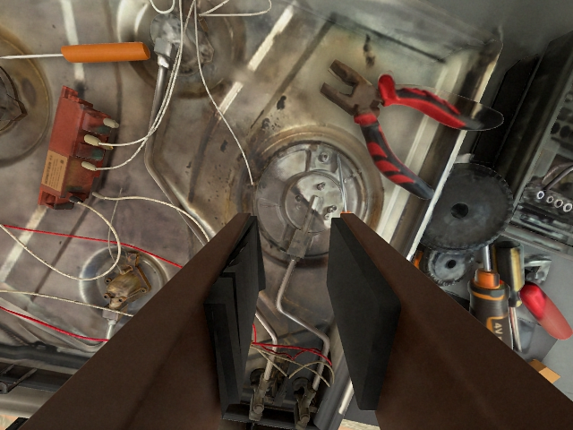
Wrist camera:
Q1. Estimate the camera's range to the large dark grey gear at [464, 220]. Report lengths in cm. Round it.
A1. The large dark grey gear at [464, 220] appears at a camera distance of 20 cm.

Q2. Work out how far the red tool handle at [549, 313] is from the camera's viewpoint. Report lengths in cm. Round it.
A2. The distance from the camera to the red tool handle at [549, 313] is 25 cm.

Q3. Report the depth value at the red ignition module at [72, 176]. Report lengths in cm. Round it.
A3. The red ignition module at [72, 176] lies at roughly 17 cm from the camera.

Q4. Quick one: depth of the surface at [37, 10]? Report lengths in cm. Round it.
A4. The distance between the camera and the surface at [37, 10] comes out to 17 cm.

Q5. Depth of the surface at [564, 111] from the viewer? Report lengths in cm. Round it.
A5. The surface at [564, 111] lies at roughly 19 cm from the camera.

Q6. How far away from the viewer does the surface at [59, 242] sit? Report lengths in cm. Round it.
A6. The photo places the surface at [59, 242] at a depth of 20 cm.

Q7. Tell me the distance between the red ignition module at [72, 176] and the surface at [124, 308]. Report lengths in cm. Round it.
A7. distance from the red ignition module at [72, 176] to the surface at [124, 308] is roughly 14 cm

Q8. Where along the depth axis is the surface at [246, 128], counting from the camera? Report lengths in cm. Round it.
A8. Looking through the camera, the surface at [246, 128] is about 20 cm away.

